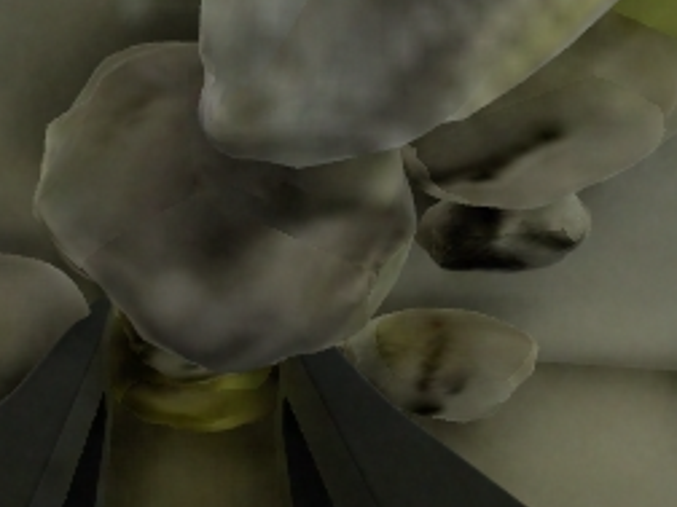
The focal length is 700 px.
### The surface at x=92, y=293 is less than 5 cm from camera, true? (Y/N)
N.

### Which is the more faraway one, the surface at x=162, y=468 or the surface at x=495, y=127? Reply in plain English.
Comparing how far the surface at x=162, y=468 and the surface at x=495, y=127 are from the camera, the farther is the surface at x=162, y=468.

### I'd like to know how much farther the surface at x=439, y=315 is than the surface at x=321, y=435 from where the camera is. Reply in plain English.
Subtracting the depth of the surface at x=321, y=435 from that of the surface at x=439, y=315 gives 3.2 cm.

### Please tell me the depth of the surface at x=490, y=25 as seen from the camera. Reply in plain English.
From the lens, the surface at x=490, y=25 is about 3.2 cm away.

### If I'm looking through this camera, how far away is the surface at x=122, y=419? Reply in plain English.
The range from the camera to the surface at x=122, y=419 is 11.6 cm.

### Give an estimate of the distance between the surface at x=439, y=315 and the surface at x=321, y=435. Reply in plain English.
The vector from the surface at x=439, y=315 to the surface at x=321, y=435 has a length of 3.8 cm.

